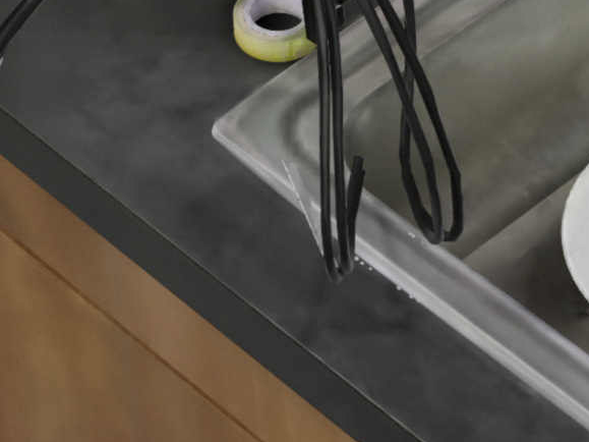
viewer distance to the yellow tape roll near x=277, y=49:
1.46 metres
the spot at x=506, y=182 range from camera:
1.58 metres
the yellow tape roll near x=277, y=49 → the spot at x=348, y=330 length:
0.18 metres
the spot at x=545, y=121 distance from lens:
1.59 metres
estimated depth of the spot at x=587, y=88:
1.61 metres
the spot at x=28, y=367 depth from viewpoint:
1.67 metres
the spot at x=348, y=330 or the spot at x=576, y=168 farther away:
the spot at x=576, y=168
